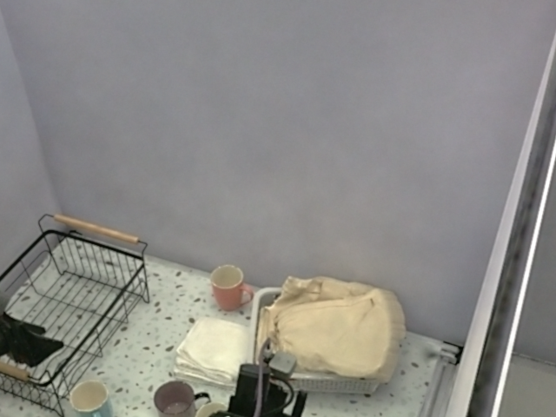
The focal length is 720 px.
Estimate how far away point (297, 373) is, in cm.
160.0
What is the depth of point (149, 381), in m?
1.73
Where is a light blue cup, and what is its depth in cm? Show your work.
Position in the image: (88, 400)
Edge pixels: (75, 415), (111, 400)
Size in pixels = sqrt((111 - 75)**2 + (415 - 400)**2) = 39 px
Physical size ~ 8.0 cm
Depth = focal length * physical size / size in pixels = 720 * 8.0 / 39 = 147.7 cm
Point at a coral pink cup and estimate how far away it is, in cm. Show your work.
Position in the image: (228, 275)
Edge pixels: (219, 266), (239, 307)
Size in pixels = sqrt((239 - 219)**2 + (307 - 266)**2) = 46 px
Physical size ~ 11.7 cm
Depth = focal length * physical size / size in pixels = 720 * 11.7 / 46 = 183.1 cm
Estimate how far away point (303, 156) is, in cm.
159.1
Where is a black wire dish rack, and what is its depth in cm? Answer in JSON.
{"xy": [13, 372], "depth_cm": 151.4}
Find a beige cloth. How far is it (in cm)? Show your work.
Position in the image: (346, 318)
Edge pixels: (259, 317), (403, 338)
Size in pixels = sqrt((403 - 259)**2 + (338 - 317)**2) = 146 px
Physical size ~ 34.3 cm
Depth = focal length * physical size / size in pixels = 720 * 34.3 / 146 = 169.2 cm
